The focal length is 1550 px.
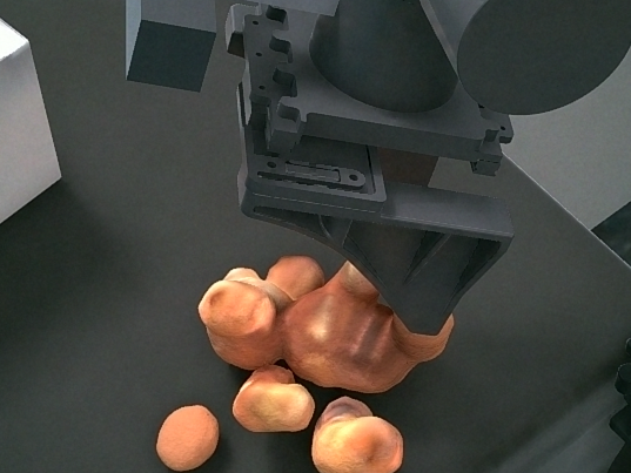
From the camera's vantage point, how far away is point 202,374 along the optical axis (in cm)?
69.2

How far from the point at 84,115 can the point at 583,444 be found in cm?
29.7

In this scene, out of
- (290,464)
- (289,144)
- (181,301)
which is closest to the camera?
(289,144)

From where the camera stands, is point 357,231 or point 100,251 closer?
point 357,231

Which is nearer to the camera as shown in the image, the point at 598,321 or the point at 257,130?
the point at 257,130

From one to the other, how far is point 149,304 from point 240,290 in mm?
74

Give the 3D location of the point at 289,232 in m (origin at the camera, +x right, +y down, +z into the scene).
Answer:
(-0.012, -0.002, 0.737)

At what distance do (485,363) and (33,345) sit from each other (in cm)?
20.4

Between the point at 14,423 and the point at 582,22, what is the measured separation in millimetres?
336

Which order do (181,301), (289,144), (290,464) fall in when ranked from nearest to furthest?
(289,144) < (290,464) < (181,301)

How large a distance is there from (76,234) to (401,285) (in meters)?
0.201

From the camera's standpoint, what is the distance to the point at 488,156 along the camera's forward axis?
563 mm

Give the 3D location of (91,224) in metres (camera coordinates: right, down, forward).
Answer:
(-0.107, -0.006, 0.741)

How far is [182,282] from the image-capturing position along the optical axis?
72.1cm

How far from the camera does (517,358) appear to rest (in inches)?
27.34

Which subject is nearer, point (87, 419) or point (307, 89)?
point (307, 89)

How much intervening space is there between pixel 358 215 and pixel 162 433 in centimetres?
16.6

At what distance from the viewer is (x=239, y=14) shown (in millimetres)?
617

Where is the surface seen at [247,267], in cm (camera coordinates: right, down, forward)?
(-3.2, 1.4, 72.5)

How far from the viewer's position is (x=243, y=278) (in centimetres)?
68.2

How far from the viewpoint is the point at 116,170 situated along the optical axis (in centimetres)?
76.0

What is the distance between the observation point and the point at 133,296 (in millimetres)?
717

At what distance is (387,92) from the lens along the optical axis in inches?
21.67
